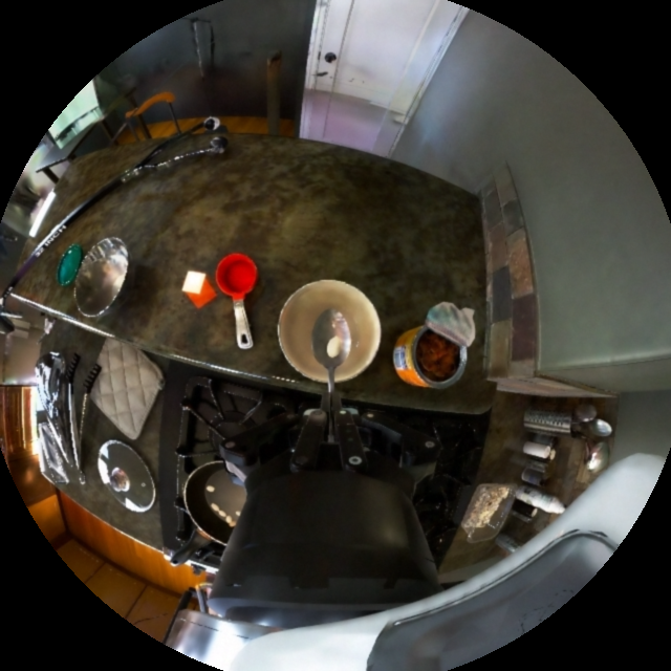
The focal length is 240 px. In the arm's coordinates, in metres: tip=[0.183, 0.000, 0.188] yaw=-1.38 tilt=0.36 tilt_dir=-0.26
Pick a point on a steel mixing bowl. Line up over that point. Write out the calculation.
Steel mixing bowl: at (98, 285)
Where the gripper would land: (318, 391)
Gap right in the picture ~ -0.378 m
Gap up in the picture ~ 0.145 m
Picture right, in the arm's axes = (cos(yaw), sin(yaw)) = (cos(-1.38), sin(-1.38)) = (0.190, -0.982)
Picture up, in the arm's axes = (-sin(yaw), cos(yaw)) = (0.982, 0.190)
Move = gap right * picture right + gap up * picture up = -0.378 * (0.190, -0.982) + 0.145 * (0.982, 0.190) = (0.071, 0.399) m
Target = tip + move = (0.183, 0.000) + (0.071, 0.399) = (0.254, 0.399) m
Length of the move = sqrt(0.071**2 + 0.399**2) = 0.405 m
Lined up already (within 0.02 m)? 0.405 >= 0.02, so no
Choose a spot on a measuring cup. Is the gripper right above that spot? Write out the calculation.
Measuring cup: at (238, 276)
Where the gripper would land: (318, 391)
Gap right in the picture ~ -0.115 m
Gap up in the picture ~ 0.154 m
Picture right, in the arm's axes = (cos(yaw), sin(yaw)) = (cos(-1.38), sin(-1.38)) = (0.190, -0.982)
Picture up, in the arm's axes = (-sin(yaw), cos(yaw)) = (0.982, 0.190)
Move = gap right * picture right + gap up * picture up = -0.115 * (0.190, -0.982) + 0.154 * (0.982, 0.190) = (0.129, 0.142) m
Target = tip + move = (0.183, 0.000) + (0.129, 0.142) = (0.312, 0.142) m
Length of the move = sqrt(0.129**2 + 0.142**2) = 0.192 m
Lined up (within 0.02 m)? 0.192 >= 0.02, so no
